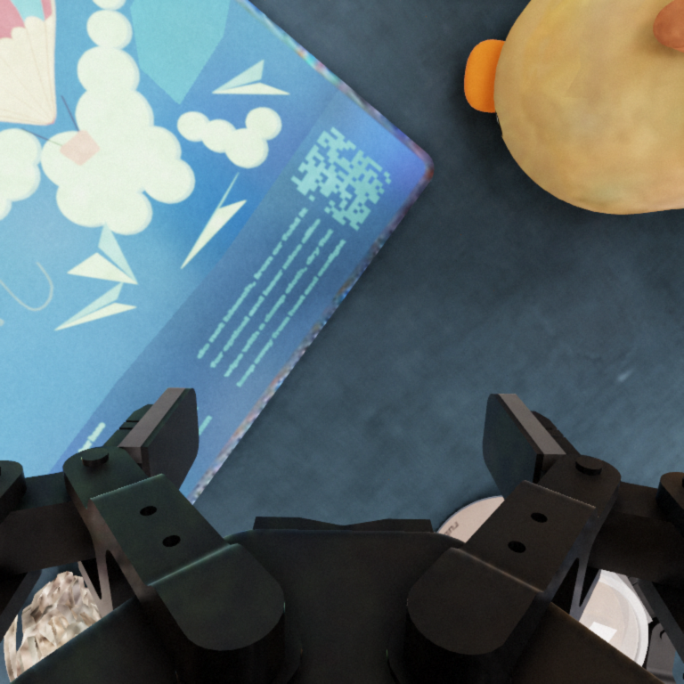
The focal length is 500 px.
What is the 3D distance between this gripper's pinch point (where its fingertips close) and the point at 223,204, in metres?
0.110

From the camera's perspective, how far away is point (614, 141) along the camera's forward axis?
0.154m

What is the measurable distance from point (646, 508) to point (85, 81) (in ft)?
0.757

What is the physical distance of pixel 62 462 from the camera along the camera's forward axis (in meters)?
0.226

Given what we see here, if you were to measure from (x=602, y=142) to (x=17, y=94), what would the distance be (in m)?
0.213

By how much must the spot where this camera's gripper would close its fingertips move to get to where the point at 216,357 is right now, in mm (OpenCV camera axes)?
(-56, -14, 71)

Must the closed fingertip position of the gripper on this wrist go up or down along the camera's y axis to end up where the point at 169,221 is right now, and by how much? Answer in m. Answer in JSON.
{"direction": "up", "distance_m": 0.072}

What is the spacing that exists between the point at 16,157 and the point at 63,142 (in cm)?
1.9

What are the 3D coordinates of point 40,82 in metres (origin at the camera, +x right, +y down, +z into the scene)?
(-0.117, -0.101, 0.194)

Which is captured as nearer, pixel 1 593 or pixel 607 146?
pixel 1 593

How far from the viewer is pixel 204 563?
65mm

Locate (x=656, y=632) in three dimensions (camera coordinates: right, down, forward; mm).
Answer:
(144, 133, 229)

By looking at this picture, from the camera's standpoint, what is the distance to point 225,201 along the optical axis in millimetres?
212

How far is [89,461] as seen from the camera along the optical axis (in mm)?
99

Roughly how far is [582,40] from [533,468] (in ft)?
0.420

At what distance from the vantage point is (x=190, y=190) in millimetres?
209

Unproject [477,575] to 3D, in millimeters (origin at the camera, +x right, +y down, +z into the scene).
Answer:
(17, 30, 64)

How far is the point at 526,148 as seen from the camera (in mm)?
178

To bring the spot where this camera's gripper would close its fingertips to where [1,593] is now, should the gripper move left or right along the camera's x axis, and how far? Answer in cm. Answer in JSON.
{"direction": "left", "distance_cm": 6.3}

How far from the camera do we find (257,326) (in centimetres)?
22.5

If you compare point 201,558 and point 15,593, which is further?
point 15,593

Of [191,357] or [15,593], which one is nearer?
[15,593]

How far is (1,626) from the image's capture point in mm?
89

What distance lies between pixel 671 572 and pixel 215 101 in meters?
0.212

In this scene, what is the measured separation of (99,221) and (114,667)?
0.187m

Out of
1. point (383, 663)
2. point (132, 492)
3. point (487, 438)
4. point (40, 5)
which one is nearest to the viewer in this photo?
point (383, 663)

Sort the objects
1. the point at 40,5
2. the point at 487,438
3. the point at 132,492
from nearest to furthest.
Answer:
the point at 132,492
the point at 487,438
the point at 40,5
